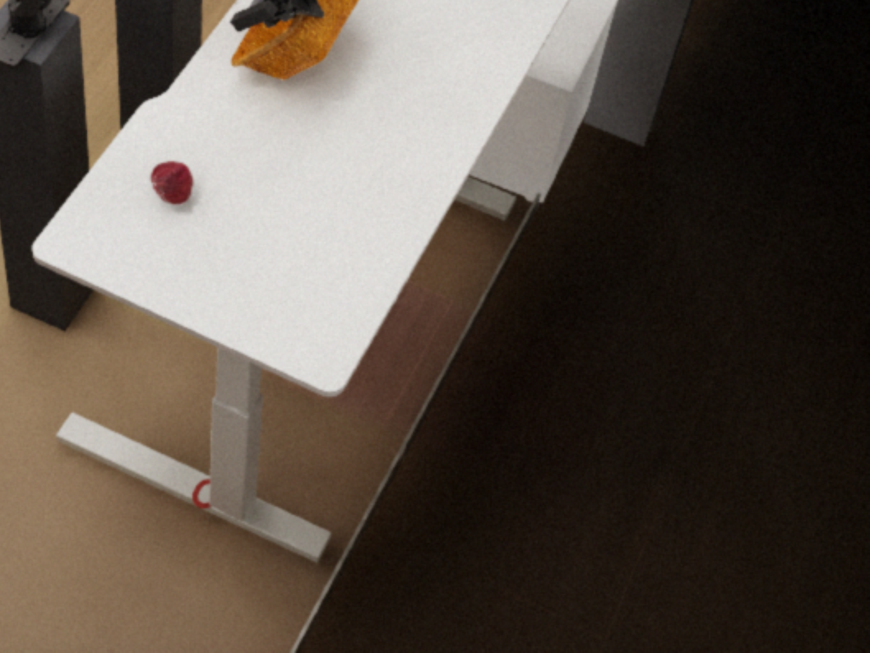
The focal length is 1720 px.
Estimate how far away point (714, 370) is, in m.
3.876
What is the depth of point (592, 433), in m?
3.749
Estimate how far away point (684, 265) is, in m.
4.061
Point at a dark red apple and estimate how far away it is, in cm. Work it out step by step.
Pixel: (168, 180)
Edges: (151, 183), (194, 183)
Apparent size = 194 - 151 = 43 px
Actual size ≈ 7.6 cm
Distance from the camera = focal length · actual size / apparent size = 1720 · 7.6 / 43 = 304.0 cm
